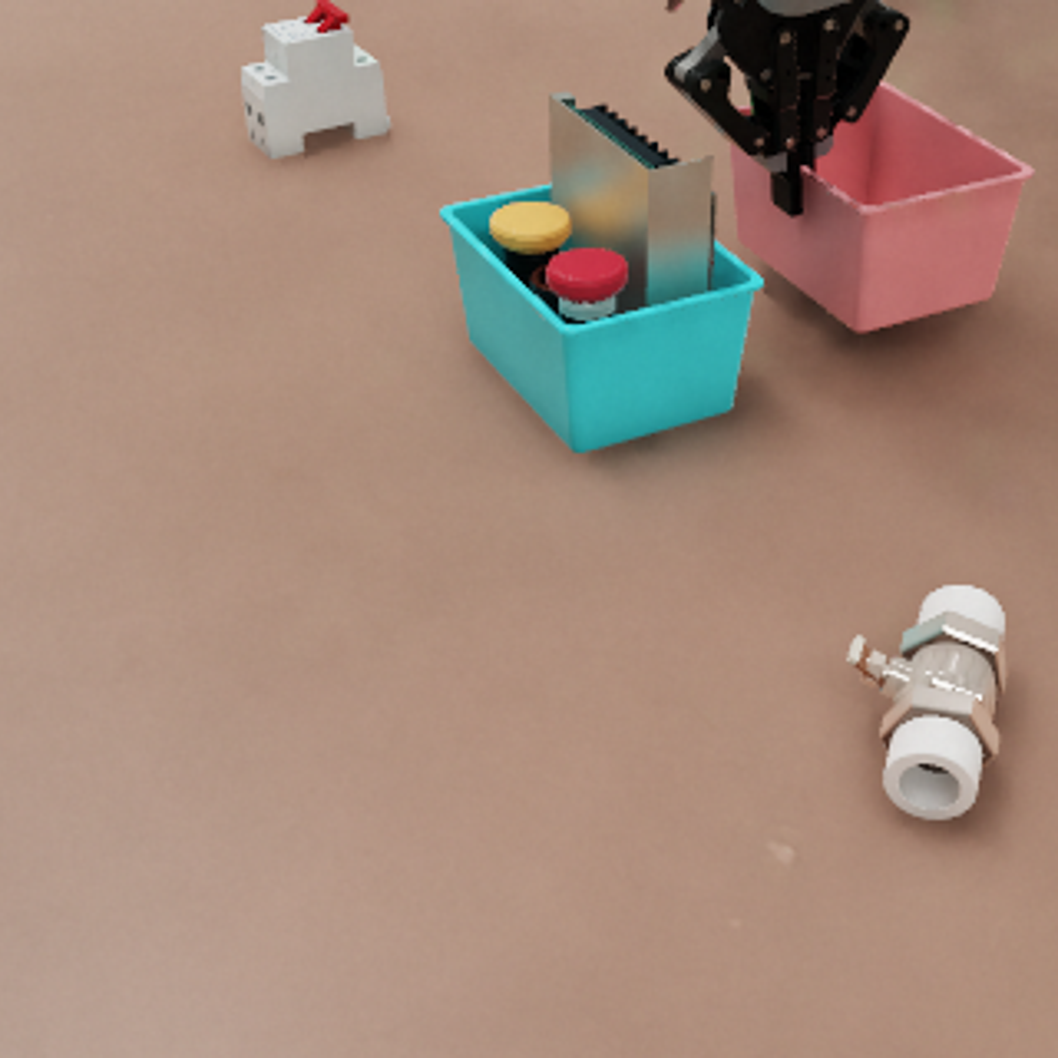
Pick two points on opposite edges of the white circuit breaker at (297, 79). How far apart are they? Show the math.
Real size ≈ 8.6 cm
Endpoints: (241, 92), (376, 61)
Apparent size = √((376 − 241)² + (92 − 61)²) = 139 px
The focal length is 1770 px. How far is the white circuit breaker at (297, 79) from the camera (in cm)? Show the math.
Depth = focal length × real size ÷ apparent size = 1770 × 8.6 ÷ 139 = 109.5 cm
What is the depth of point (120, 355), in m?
0.914
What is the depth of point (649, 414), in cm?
86.0
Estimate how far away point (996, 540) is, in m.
0.808
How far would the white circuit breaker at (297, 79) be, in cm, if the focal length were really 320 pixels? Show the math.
Depth = focal length × real size ÷ apparent size = 320 × 8.6 ÷ 139 = 19.8 cm
